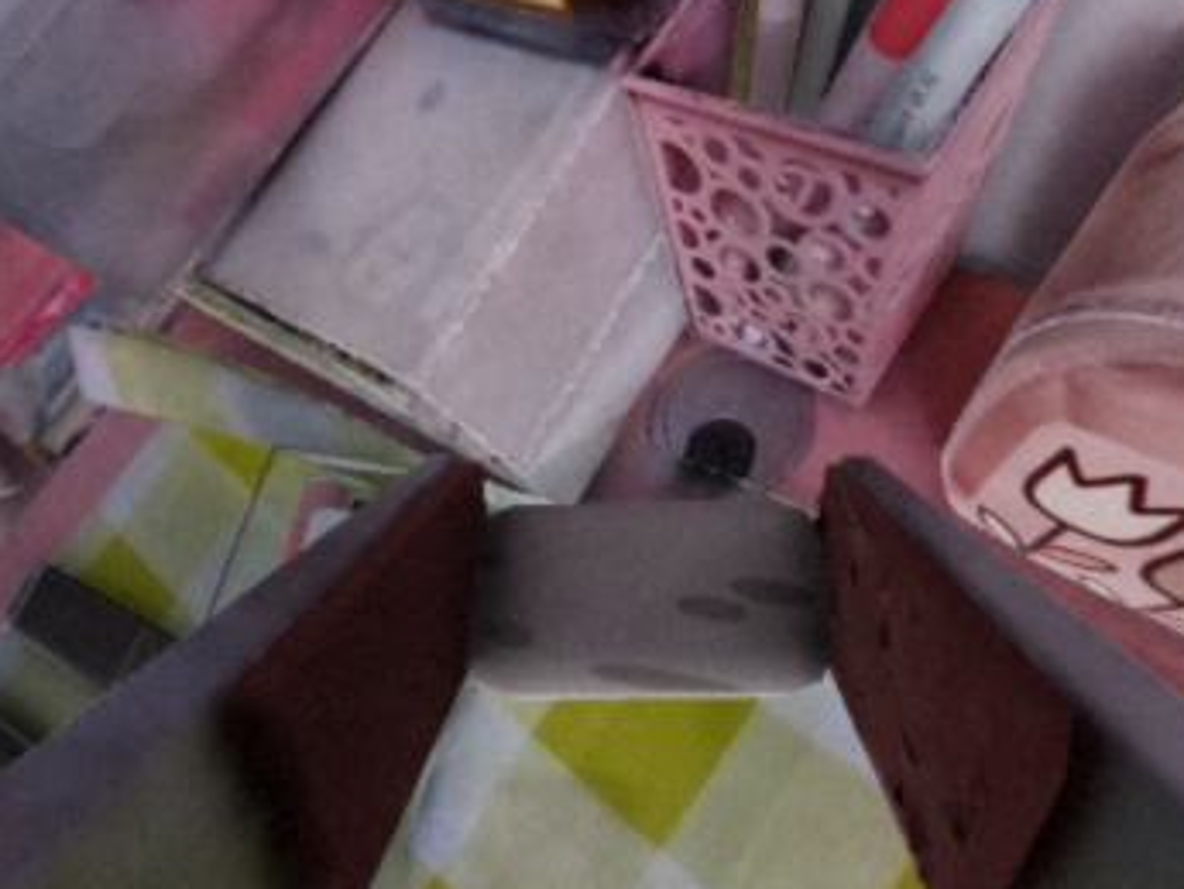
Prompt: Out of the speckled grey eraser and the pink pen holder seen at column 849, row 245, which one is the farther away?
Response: The pink pen holder.

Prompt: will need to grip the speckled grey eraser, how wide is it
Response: 2.3 cm.

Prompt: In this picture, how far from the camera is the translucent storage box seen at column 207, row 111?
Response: 12.9 cm.

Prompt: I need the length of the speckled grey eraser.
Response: 4.0 cm.

